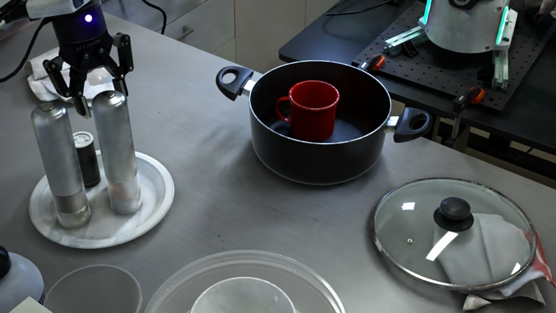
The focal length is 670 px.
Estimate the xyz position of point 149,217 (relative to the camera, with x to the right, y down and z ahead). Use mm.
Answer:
(-205, 97, 1072)

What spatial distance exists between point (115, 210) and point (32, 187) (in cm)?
16.4

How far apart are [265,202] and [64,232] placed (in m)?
0.321

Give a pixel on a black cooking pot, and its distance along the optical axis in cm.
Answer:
(369,99), 123.3 cm

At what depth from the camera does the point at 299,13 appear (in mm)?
2660

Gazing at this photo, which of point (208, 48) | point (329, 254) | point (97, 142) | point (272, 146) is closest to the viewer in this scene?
point (329, 254)

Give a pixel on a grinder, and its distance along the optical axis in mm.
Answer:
[119, 193], 1046 mm

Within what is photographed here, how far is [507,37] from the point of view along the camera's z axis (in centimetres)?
132.0

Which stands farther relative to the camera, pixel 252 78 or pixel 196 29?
pixel 196 29

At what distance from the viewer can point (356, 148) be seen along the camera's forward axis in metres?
1.085

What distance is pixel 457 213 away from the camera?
1.006 m

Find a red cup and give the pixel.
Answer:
(315, 118)

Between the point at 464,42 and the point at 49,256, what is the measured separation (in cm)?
83.8

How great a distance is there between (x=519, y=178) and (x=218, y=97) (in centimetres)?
58.1

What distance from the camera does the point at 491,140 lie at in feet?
8.257

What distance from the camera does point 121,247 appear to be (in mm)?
1029

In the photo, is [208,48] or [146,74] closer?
[146,74]

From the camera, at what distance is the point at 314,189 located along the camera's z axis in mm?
1135

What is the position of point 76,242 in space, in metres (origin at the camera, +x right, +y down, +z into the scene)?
(-0.303, 0.129, 1.010)

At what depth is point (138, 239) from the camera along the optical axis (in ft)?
3.422

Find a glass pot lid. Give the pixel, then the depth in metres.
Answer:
[418, 244], 1.002 metres
